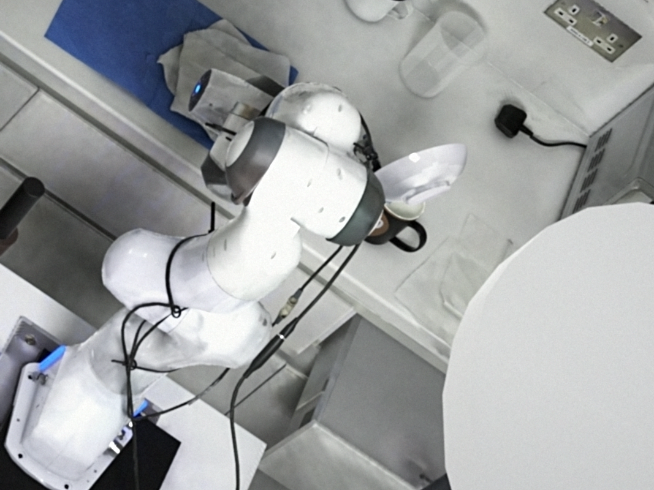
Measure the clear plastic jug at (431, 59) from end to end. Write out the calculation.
Actual size ≈ 15.4 cm
Edge pixels: (402, 79), (480, 26)
Size in the image = sqrt((480 - 402)^2 + (79 - 26)^2) = 94 px
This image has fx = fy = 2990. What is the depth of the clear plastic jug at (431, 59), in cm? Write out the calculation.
Distance from the camera = focal length * actual size / size in the image = 2990 * 15.4 / 94 = 489.9 cm
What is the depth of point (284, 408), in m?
4.875
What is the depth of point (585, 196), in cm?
485.3
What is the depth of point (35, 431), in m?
4.222
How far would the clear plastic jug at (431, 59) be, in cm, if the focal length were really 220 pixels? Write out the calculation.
Distance from the camera = focal length * actual size / size in the image = 220 * 15.4 / 94 = 36.0 cm
